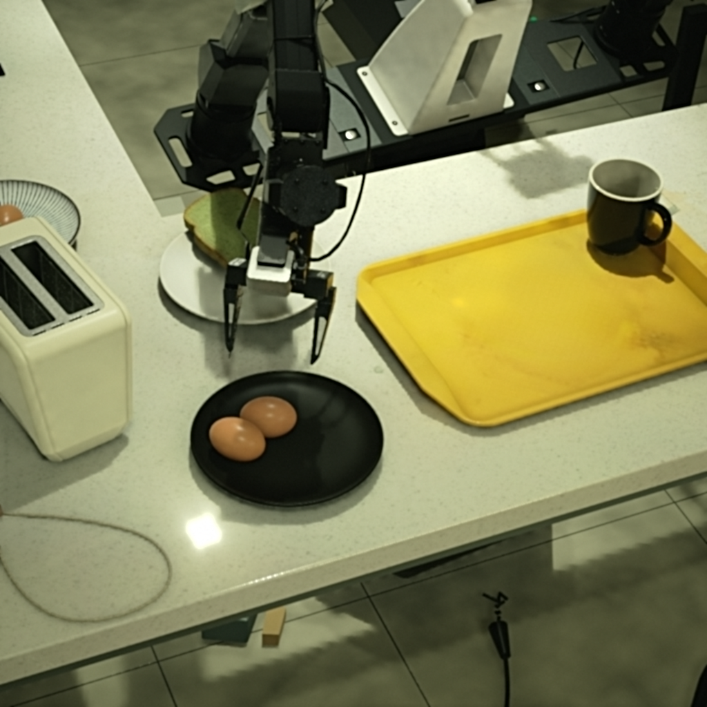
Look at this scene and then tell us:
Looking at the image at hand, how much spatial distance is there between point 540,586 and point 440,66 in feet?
3.234

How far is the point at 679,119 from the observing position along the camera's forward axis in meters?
2.123

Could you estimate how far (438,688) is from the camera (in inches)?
95.30

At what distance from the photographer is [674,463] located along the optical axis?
1622mm

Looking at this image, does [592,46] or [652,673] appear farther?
[652,673]

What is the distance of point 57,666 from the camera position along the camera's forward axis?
1.422m

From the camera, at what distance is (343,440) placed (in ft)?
5.262

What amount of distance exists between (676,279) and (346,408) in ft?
1.553

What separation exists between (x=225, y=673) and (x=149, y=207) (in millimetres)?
861

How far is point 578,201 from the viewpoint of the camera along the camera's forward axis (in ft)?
6.446

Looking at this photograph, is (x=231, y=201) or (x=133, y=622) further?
(x=231, y=201)

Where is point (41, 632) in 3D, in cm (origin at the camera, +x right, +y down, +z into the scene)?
(-28.8, 25.7, 140.8)

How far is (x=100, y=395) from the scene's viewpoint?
1.543 m

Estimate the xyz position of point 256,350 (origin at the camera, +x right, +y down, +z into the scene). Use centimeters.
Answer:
(-10.9, -0.4, 171.8)

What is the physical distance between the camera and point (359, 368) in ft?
5.587

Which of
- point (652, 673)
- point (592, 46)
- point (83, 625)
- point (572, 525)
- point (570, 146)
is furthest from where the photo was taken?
point (572, 525)

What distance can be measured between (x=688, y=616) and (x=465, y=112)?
97.5cm
